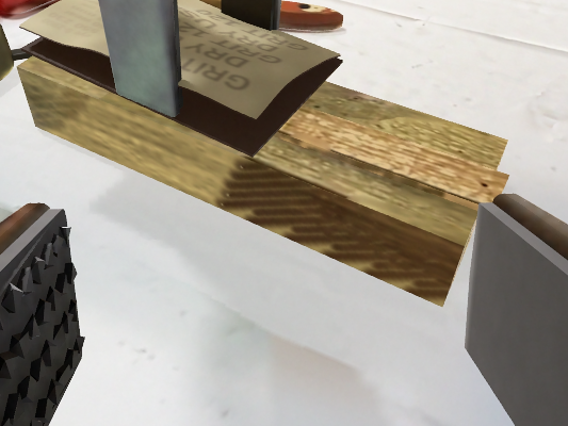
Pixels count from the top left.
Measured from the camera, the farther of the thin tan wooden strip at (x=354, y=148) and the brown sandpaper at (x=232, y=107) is the thin tan wooden strip.
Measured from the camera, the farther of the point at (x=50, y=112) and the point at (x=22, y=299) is the point at (x=50, y=112).
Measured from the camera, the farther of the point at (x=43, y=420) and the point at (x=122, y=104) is the point at (x=122, y=104).
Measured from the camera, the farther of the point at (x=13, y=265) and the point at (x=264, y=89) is the point at (x=264, y=89).
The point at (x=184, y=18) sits 9.2 inches from the camera.
